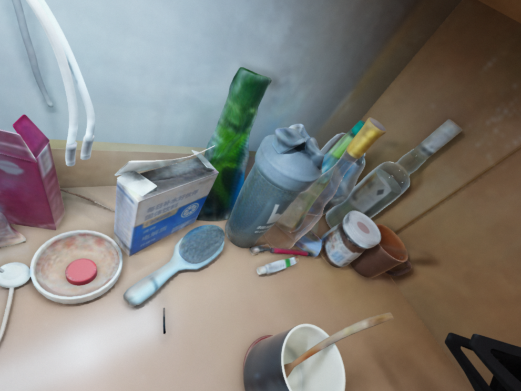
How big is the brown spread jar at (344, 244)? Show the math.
Real size ≈ 13.2 cm
Endpoints: (325, 261), (372, 220)
Size in the image = √((372 − 325)² + (261 − 220)²) = 62 px
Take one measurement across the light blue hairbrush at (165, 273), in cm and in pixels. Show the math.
Real size ≈ 17.1 cm
Endpoints: (127, 304), (222, 228)
Size in the image = √((222 − 127)² + (304 − 228)²) = 122 px
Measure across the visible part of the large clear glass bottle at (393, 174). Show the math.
Real size ≈ 7.5 cm
Endpoints: (383, 162), (405, 190)
Size in the image = √((405 − 383)² + (190 − 162)²) = 36 px
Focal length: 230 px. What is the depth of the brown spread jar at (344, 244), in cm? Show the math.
Distance from the camera = focal length × real size ÷ size in the image = 230 × 13.2 ÷ 62 = 49.0 cm
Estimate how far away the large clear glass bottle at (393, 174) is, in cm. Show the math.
Distance from the camera = focal length × real size ÷ size in the image = 230 × 7.5 ÷ 36 = 47.9 cm
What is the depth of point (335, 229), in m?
0.505
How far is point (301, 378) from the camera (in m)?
0.341
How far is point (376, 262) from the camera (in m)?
0.512
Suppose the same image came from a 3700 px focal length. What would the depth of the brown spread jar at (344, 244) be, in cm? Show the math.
Distance from the camera = focal length × real size ÷ size in the image = 3700 × 13.2 ÷ 62 = 787.7 cm
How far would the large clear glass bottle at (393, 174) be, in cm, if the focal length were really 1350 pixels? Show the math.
Distance from the camera = focal length × real size ÷ size in the image = 1350 × 7.5 ÷ 36 = 281.2 cm
